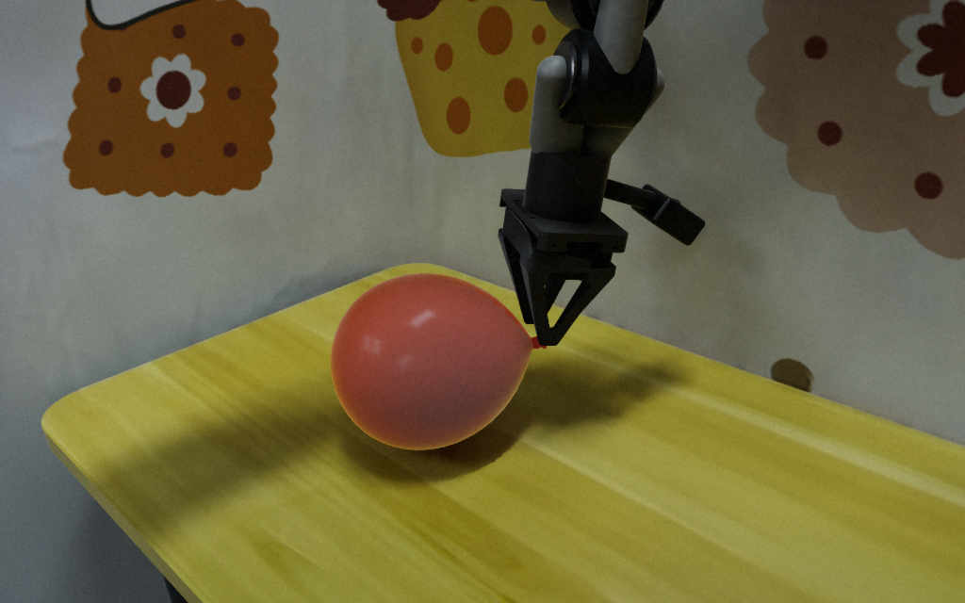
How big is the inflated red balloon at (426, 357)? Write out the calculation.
True span ≈ 13.4 cm
Endpoints: (359, 427), (489, 293)
Apparent span = √((489 − 359)² + (427 − 293)²) = 187 px
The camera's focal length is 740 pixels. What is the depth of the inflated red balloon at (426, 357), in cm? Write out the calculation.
Distance from the camera = focal length × true span / apparent span = 740 × 13.4 / 187 = 53.0 cm
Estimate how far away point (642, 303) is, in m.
0.705
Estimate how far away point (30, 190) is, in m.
0.637
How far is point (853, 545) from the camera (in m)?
0.460
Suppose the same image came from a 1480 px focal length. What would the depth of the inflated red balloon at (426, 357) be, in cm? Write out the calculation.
Distance from the camera = focal length × true span / apparent span = 1480 × 13.4 / 187 = 106.1 cm
